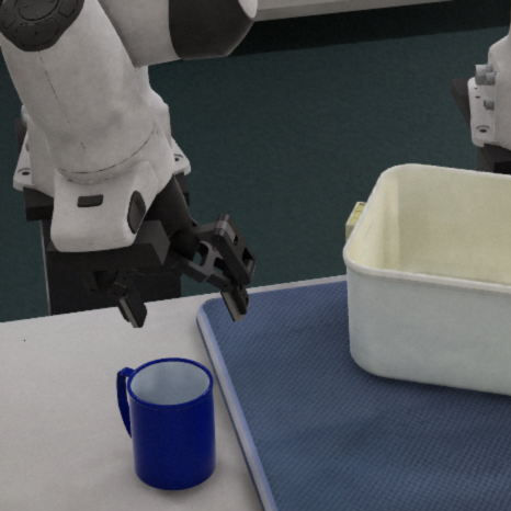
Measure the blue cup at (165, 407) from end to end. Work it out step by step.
Actual size: about 11.2 cm
Opposite edges: (163, 358), (169, 490)
Size in the image = sqrt((169 - 163)^2 + (490 - 358)^2) = 132 px
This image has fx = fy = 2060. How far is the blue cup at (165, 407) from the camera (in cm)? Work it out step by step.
Distance from the camera = focal length * actual size / size in the image = 2060 * 11.2 / 132 = 174.8 cm
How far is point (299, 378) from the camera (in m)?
1.859
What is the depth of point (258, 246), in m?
3.567
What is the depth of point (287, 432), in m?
1.790
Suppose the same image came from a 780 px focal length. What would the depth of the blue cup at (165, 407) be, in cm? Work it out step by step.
Distance from the camera = focal length * actual size / size in the image = 780 * 11.2 / 132 = 66.2 cm
